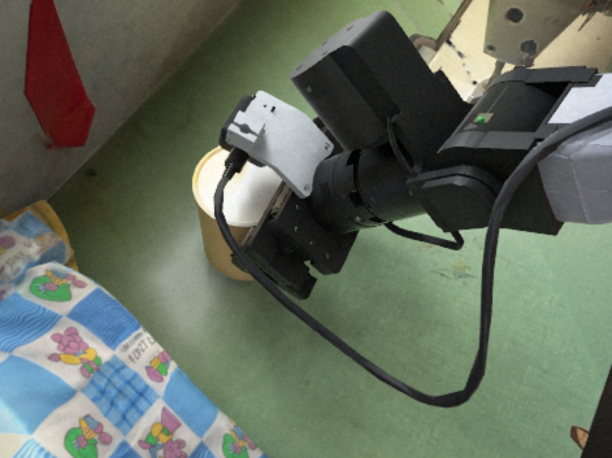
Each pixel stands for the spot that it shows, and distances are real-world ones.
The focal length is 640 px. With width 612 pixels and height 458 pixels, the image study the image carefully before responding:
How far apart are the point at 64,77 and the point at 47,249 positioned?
148 mm

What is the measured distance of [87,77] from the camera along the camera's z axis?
56.8 centimetres

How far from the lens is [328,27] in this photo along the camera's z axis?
2.454 ft

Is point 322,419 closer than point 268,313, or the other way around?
point 322,419

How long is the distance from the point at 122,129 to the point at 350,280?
284 millimetres

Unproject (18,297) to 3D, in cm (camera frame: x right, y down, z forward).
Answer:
(-19.2, 4.6, 42.0)

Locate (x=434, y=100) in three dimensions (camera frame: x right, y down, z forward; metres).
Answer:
(0.074, -0.074, 0.373)

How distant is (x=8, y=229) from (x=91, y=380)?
0.513 ft

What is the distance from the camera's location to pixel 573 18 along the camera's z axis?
573 millimetres

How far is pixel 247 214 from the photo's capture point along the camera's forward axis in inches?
19.43

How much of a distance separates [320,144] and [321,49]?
0.302 feet

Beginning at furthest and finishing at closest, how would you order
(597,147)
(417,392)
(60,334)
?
(60,334) > (417,392) > (597,147)

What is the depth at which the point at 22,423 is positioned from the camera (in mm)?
364

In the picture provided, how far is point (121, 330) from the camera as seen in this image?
0.443 meters

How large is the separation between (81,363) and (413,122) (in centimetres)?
25.5

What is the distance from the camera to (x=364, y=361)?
40.1 cm

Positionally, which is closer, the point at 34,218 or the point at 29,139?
the point at 34,218

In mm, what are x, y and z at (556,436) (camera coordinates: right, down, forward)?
(197, 164, 512)

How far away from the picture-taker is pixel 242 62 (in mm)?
711

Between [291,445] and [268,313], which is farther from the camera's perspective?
[268,313]

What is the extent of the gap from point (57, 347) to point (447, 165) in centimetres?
26.6

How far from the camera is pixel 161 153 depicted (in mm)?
638

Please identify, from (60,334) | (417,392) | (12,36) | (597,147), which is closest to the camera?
(597,147)
